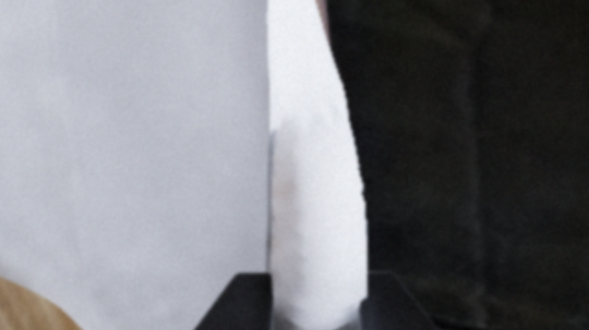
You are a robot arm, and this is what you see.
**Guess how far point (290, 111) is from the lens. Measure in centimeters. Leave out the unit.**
9.7

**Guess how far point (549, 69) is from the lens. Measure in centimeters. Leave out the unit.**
65.3

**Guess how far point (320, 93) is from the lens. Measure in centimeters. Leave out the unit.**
9.9

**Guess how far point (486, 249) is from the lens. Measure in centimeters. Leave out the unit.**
81.2

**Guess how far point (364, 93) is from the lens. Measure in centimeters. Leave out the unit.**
71.5

